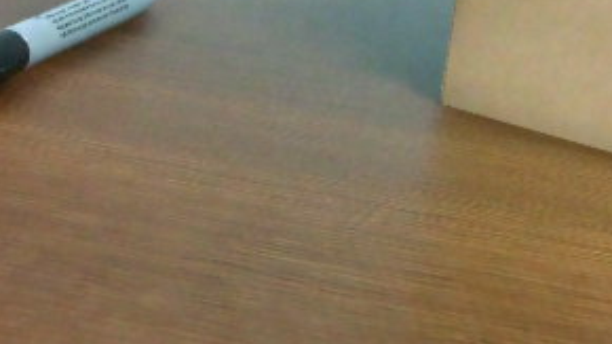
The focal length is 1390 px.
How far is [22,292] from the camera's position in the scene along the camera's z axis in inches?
9.38

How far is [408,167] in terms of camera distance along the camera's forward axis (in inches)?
12.54

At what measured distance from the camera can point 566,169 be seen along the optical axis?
12.97 inches

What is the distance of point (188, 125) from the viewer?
330 millimetres

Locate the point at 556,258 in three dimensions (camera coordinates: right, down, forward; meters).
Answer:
(0.050, 0.017, 0.277)

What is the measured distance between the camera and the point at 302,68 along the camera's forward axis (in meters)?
0.387

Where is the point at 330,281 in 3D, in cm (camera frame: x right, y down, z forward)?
(0.4, 2.0, 25.5)

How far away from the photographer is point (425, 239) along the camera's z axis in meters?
0.279

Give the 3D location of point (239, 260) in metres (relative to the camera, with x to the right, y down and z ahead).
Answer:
(-0.012, 0.016, 0.260)

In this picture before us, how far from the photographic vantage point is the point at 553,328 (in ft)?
0.808

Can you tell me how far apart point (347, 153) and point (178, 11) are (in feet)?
0.419

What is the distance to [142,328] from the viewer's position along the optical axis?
0.230 m

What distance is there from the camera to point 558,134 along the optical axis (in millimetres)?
351
